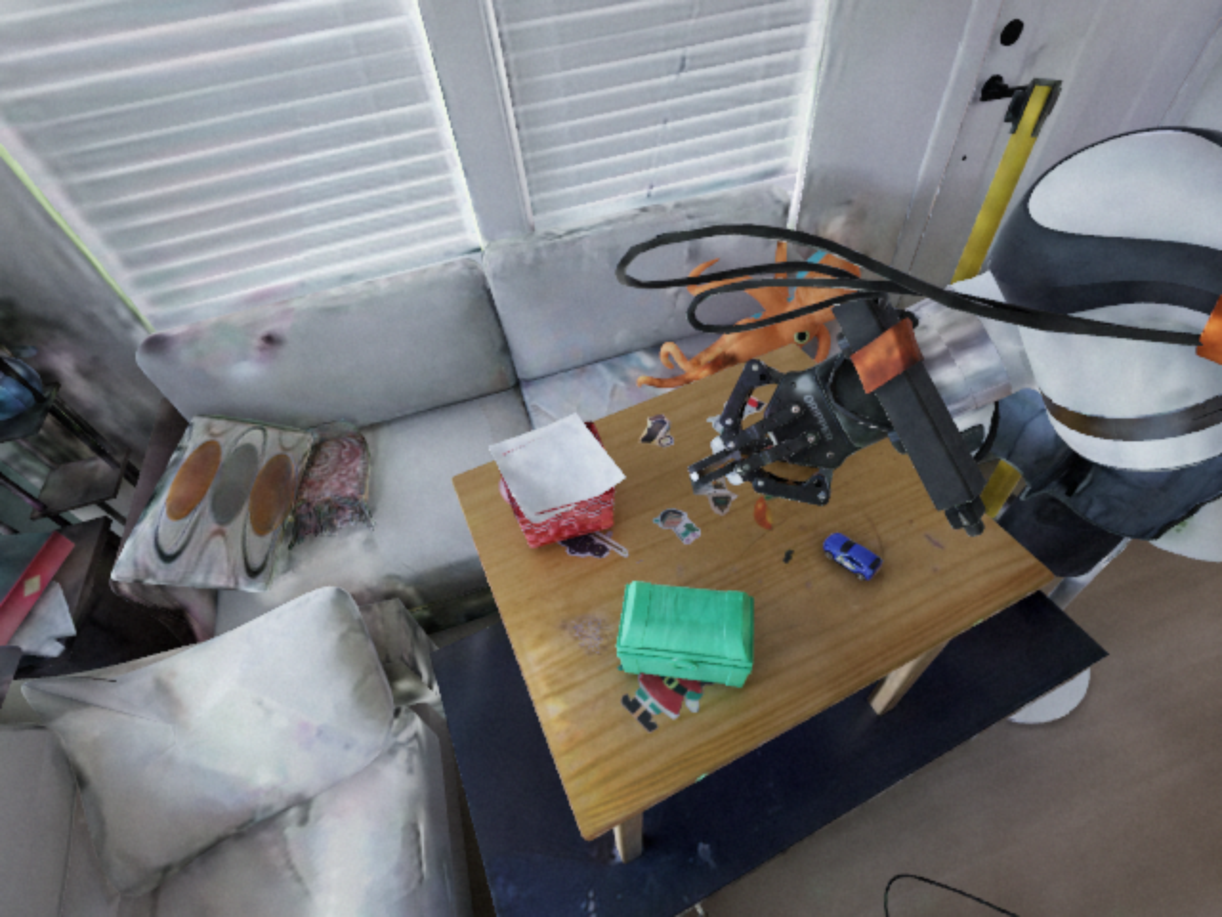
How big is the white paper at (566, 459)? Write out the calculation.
True size ≈ 12.6 cm
Edge pixels: (509, 487), (599, 443)
Apparent size = √((599 - 509)² + (487 - 443)²) = 100 px
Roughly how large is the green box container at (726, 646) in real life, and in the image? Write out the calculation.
True size ≈ 13.5 cm
Edge pixels: (620, 623), (753, 641)
Apparent size = √((753 - 620)² + (641 - 623)²) = 134 px
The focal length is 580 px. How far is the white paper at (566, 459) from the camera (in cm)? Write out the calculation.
Depth = focal length × true size / apparent size = 580 × 12.6 / 100 = 73.1 cm
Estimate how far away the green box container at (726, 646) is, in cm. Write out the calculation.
Depth = focal length × true size / apparent size = 580 × 13.5 / 134 = 58.4 cm
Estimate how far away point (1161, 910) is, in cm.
118.9
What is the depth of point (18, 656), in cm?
104.1
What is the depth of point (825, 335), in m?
1.66
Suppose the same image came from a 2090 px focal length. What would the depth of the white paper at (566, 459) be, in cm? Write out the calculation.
Depth = focal length × true size / apparent size = 2090 × 12.6 / 100 = 263.3 cm
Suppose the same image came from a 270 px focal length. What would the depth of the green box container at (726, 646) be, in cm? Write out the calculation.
Depth = focal length × true size / apparent size = 270 × 13.5 / 134 = 27.2 cm
